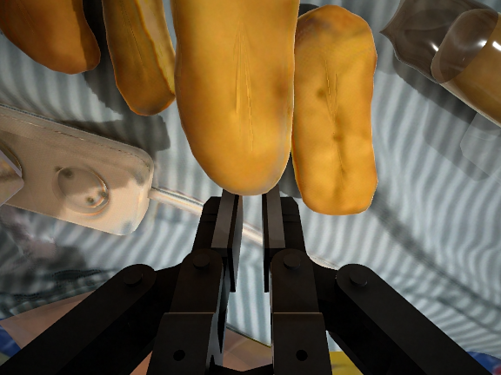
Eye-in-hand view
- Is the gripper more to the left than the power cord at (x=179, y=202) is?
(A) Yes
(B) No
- (B)
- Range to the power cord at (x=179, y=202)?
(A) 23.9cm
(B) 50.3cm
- (A)
